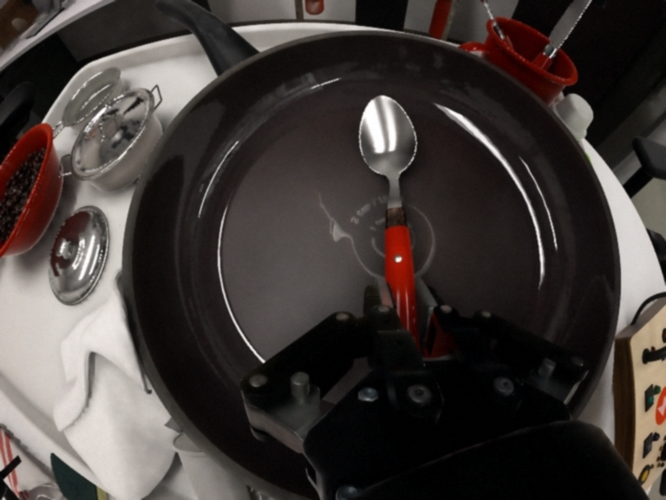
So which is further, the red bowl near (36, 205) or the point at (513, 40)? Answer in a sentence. Of the red bowl near (36, 205) and the point at (513, 40), the one with the larger depth is the point at (513, 40).
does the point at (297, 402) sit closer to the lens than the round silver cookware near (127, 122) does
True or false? true
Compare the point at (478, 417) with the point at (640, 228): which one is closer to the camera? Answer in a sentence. Of the point at (478, 417) and the point at (640, 228), the shallower in depth is the point at (478, 417).
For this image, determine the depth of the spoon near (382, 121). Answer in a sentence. From where the picture was taken, the spoon near (382, 121) is about 198 mm away.
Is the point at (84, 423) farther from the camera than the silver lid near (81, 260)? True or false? false
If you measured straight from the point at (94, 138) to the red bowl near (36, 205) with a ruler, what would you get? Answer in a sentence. The point at (94, 138) and the red bowl near (36, 205) are 85 mm apart.
